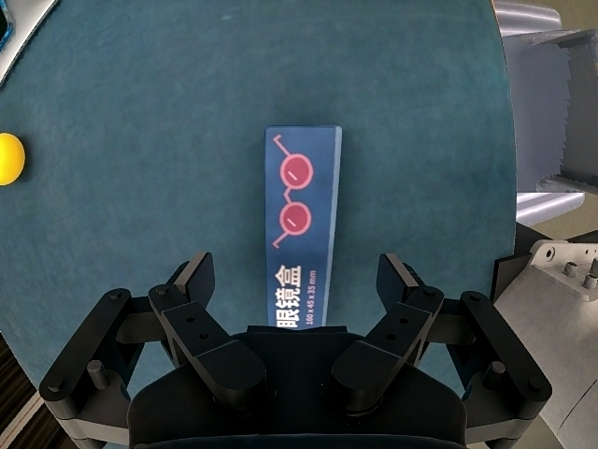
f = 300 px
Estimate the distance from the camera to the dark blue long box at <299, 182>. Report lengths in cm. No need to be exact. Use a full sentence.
Measured from the camera, the dark blue long box at <299, 182> is 18 centimetres away.
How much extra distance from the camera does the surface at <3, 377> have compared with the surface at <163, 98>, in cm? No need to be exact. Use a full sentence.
From the camera, the surface at <3, 377> is more distant than the surface at <163, 98> by 30 centimetres.
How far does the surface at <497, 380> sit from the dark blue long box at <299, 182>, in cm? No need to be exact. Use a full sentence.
distance from the dark blue long box at <299, 182> to the surface at <497, 380> is roughly 15 centimetres
